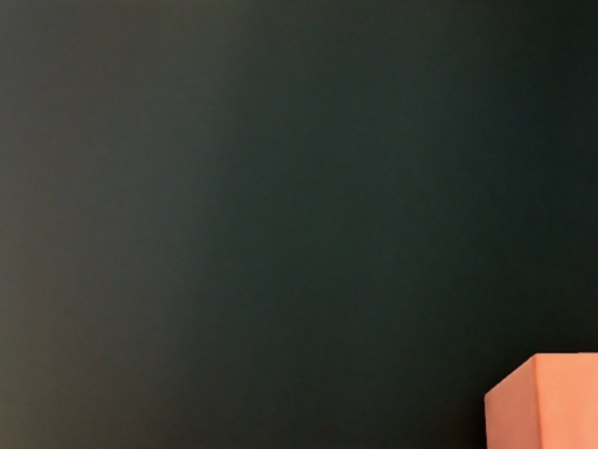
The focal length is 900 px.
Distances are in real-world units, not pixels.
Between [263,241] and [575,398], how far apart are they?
0.204ft

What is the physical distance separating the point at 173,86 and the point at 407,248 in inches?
2.01

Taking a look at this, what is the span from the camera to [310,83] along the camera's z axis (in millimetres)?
161

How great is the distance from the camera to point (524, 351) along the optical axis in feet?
0.475

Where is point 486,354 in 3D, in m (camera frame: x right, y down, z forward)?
(0.030, 0.021, 0.145)

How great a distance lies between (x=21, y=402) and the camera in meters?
0.144

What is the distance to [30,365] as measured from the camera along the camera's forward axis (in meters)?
0.146

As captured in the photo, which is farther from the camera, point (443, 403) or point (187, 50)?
point (187, 50)

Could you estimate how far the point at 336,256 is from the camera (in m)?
0.151

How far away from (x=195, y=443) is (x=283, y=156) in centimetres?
5.1

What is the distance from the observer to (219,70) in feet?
0.534

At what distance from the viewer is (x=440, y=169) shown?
0.510 ft

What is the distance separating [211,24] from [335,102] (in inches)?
1.10

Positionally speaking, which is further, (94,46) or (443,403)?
(94,46)

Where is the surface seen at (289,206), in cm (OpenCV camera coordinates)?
(-0.2, -0.3, 15.4)

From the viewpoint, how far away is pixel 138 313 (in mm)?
148

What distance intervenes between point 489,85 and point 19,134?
3.31 inches

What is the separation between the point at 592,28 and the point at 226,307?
8.4 centimetres

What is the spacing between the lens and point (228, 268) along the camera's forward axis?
0.494 feet

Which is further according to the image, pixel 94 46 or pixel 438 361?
pixel 94 46

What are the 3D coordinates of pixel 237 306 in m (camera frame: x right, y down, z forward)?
(-0.010, 0.013, 0.148)
